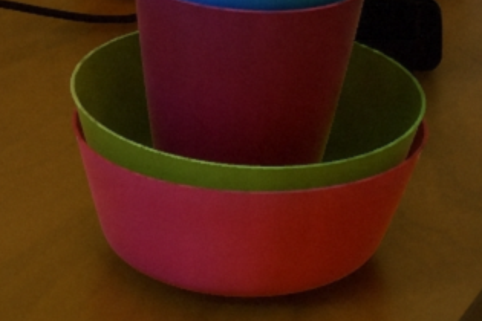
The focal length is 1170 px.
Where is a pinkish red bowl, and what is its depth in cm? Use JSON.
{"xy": [138, 207], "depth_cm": 36.3}
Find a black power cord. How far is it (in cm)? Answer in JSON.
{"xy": [133, 17], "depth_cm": 64.1}
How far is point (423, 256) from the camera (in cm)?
40.9
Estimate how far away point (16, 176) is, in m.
0.46
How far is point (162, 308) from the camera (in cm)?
37.6
